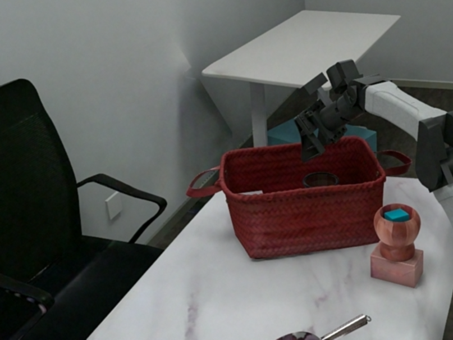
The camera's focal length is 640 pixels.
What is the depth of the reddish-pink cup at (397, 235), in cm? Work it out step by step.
Real size: about 12.2 cm
Opposite edges: (397, 203), (397, 261)
Apparent size = 261 - 203 = 58 px
Depth = focal length * real size / apparent size = 640 * 12.2 / 58 = 134.6 cm
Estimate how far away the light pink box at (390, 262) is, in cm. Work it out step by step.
Real size: about 11.7 cm
Opposite edges: (370, 258), (423, 270)
Apparent size = sqrt((423 - 370)^2 + (270 - 258)^2) = 54 px
Depth = focal length * real size / apparent size = 640 * 11.7 / 54 = 138.7 cm
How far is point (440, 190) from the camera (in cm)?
115.1
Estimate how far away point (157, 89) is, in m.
2.800
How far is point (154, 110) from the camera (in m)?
2.792
